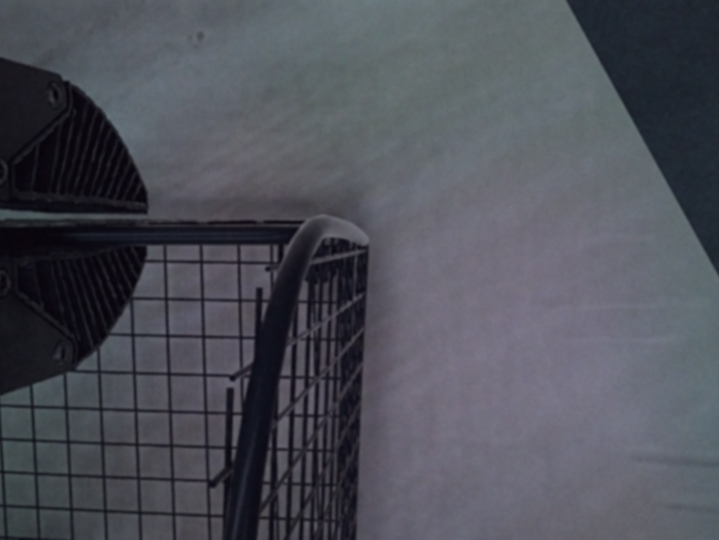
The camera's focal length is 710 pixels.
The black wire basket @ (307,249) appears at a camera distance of 4.5 inches.
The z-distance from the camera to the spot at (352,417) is 8.7 inches.
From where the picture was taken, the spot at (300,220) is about 6.1 inches away.
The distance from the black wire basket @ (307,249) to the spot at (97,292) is 2.8 inches.
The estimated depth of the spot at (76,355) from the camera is 5.9 inches.
